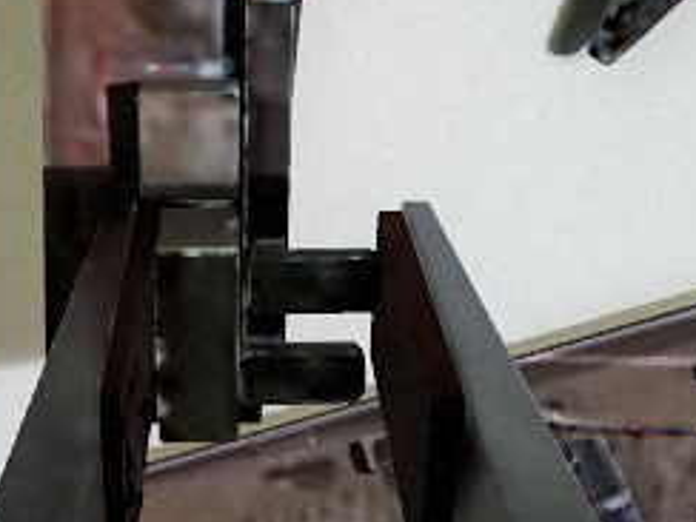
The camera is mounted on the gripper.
Depth difference? pixel (375,509) vs. pixel (1,7). No need to be exact. Reply in plain English.
Answer:
Pixel (375,509) sits 0.04 m further back.
Which of pixel (646,355) and pixel (55,138) is at the front, depth-wise? Reply in plain English.
Answer:
Pixel (55,138) is closer.
Quick one: depth of pixel (435,309)? No need to be exact. Reply in plain English.
Answer:
Its depth is about 0.12 m.
Distance of pixel (52,101) from the lens? No need to be exact. Reply in plain English.
Answer:
The depth is 0.13 m.
Guess how far pixel (403,232) is from the lens. No need to be exact. Reply in plain English.
Answer:
Depth: 0.13 m.
how far apart pixel (52,101) and pixel (403,232)
No need to be exact. Reply in plain English.
Answer:
Approximately 0.04 m.
